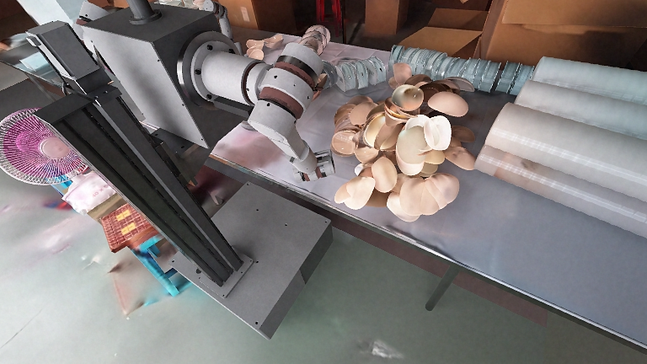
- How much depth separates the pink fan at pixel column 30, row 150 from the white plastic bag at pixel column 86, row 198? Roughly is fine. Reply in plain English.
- Taking the pink fan at pixel column 30, row 150 as the reference, the white plastic bag at pixel column 86, row 198 is farther away by 23 centimetres.
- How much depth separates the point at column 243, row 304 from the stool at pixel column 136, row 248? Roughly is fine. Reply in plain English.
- Taking the point at column 243, row 304 as the reference, the stool at pixel column 136, row 248 is farther away by 17 centimetres.
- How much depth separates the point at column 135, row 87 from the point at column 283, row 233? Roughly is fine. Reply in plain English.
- Taking the point at column 135, row 87 as the reference, the point at column 283, row 233 is farther away by 61 centimetres.
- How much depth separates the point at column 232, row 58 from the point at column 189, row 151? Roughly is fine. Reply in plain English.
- Taking the point at column 232, row 58 as the reference, the point at column 189, row 151 is farther away by 19 centimetres.
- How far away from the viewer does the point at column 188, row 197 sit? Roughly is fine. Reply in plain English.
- The distance from the camera to the point at column 188, row 197 comes out to 80 centimetres.
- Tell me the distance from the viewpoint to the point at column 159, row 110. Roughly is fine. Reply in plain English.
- The photo places the point at column 159, row 110 at a depth of 72 centimetres.
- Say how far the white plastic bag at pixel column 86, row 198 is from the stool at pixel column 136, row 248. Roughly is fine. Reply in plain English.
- As the crow flies, the white plastic bag at pixel column 86, row 198 to the stool at pixel column 136, row 248 is 43 centimetres.
